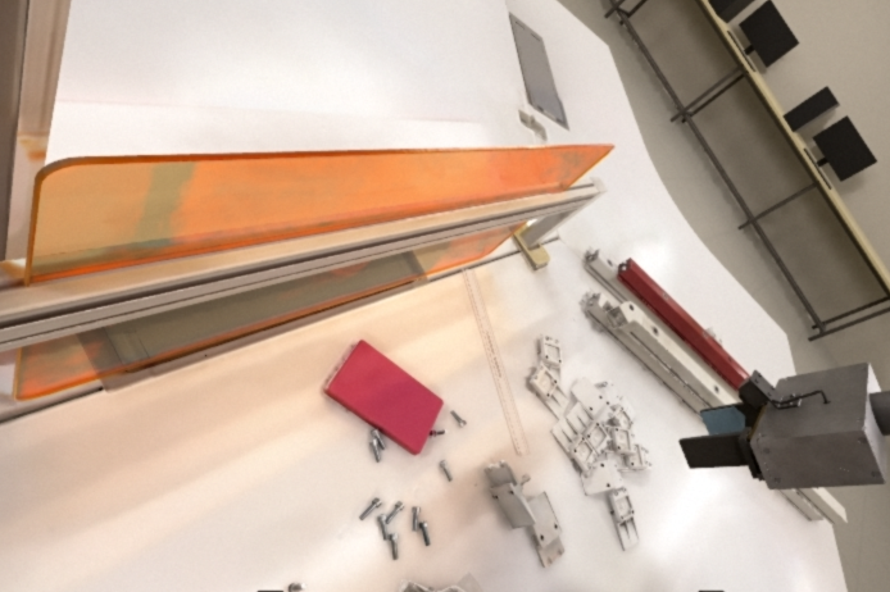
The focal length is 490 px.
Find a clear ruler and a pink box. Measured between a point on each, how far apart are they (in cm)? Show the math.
Clear ruler: pixel (484, 318), depth ≈ 78.5 cm
Pink box: pixel (373, 377), depth ≈ 59.4 cm
Difference in the image plane ≈ 13.9 cm
Depth difference = 78.5 − 59.4 = 19.1 cm
Distance = √(difference in the image plane² + depth difference²) = √(13.9² + 19.1²) = 23.6 cm
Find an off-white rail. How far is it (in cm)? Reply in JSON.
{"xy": [693, 381], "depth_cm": 103.5}
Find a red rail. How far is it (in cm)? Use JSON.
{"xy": [694, 337], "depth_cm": 114.7}
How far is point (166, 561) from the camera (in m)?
0.405
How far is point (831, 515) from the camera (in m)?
1.227
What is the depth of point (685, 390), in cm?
105.7
